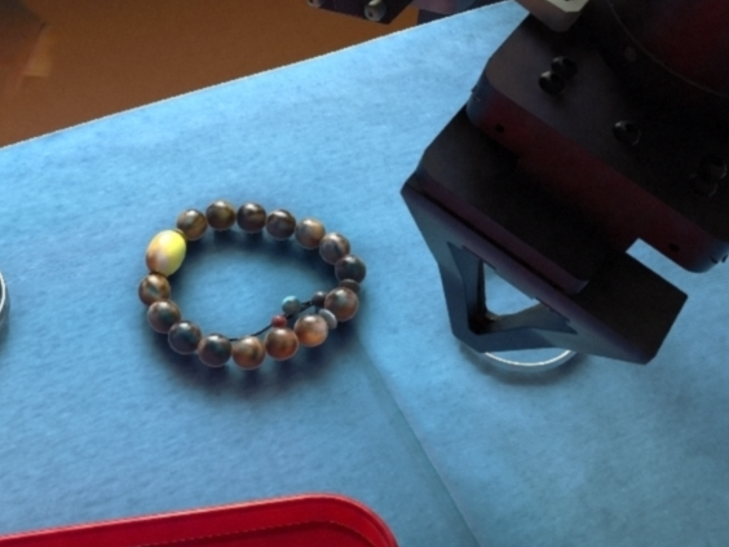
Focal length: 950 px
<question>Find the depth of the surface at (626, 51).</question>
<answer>206 millimeters</answer>
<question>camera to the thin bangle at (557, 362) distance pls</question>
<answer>317 millimeters</answer>
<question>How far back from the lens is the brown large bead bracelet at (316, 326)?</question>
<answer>309 millimeters</answer>
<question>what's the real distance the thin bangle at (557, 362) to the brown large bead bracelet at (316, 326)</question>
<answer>81 millimeters</answer>
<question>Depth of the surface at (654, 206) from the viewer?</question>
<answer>198 millimeters</answer>
